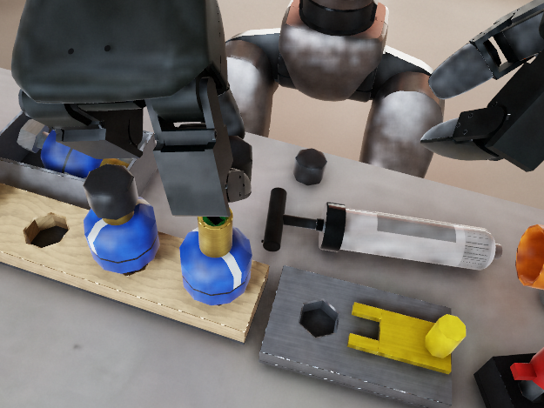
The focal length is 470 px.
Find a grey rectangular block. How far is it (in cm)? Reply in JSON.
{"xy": [315, 312], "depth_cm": 34.9}
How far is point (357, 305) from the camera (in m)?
0.334
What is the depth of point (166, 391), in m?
0.309
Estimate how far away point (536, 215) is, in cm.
43.8
